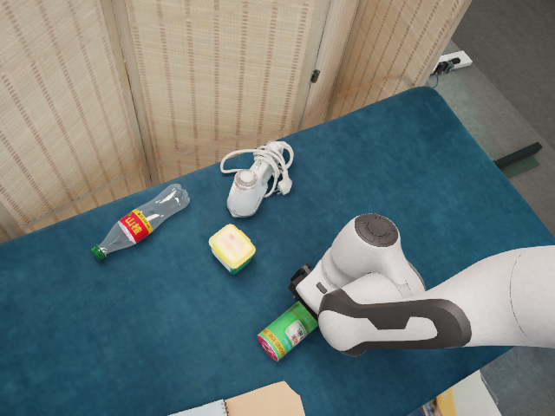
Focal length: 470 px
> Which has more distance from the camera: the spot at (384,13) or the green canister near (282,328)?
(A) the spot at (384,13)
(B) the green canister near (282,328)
A
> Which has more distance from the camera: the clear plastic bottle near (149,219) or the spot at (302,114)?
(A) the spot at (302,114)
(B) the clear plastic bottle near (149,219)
A
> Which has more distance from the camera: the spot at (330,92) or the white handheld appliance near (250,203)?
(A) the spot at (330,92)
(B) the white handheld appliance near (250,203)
A
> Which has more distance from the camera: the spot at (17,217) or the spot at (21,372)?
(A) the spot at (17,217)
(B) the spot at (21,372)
A
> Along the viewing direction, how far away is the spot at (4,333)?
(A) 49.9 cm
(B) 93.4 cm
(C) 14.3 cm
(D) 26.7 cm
B
